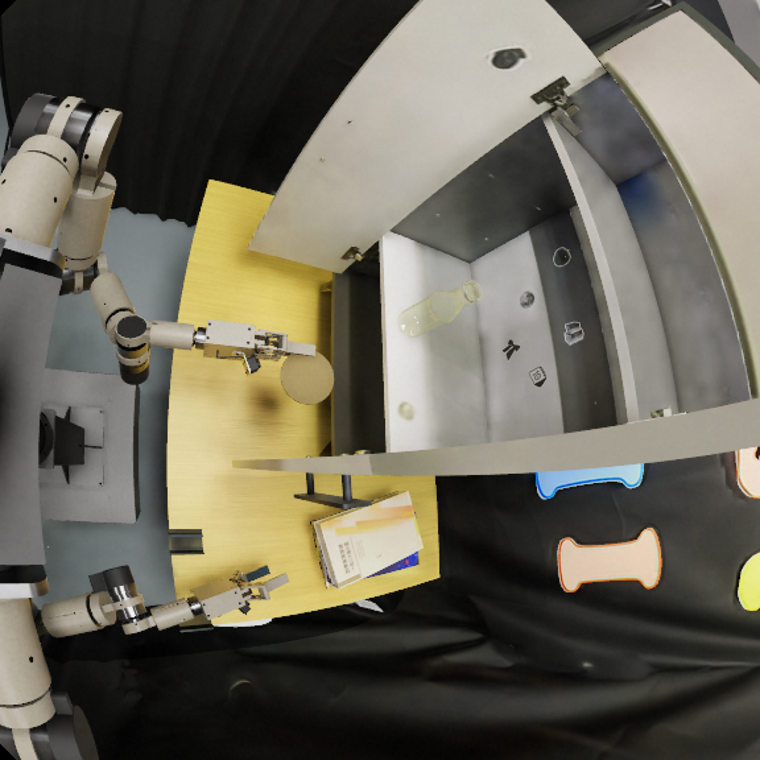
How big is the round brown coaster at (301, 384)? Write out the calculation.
Actual size ≈ 8.7 cm
Edges: (307, 356), (307, 405)
Apparent size = 405 − 356 = 49 px
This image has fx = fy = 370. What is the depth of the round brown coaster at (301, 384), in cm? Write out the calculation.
Distance from the camera = focal length × actual size ÷ apparent size = 370 × 8.7 ÷ 49 = 65.7 cm
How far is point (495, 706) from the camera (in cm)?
63.2
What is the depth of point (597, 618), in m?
0.752
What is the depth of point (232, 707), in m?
0.650
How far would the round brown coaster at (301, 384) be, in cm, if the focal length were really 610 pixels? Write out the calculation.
Distance from the camera = focal length × actual size ÷ apparent size = 610 × 8.7 ÷ 49 = 108.3 cm
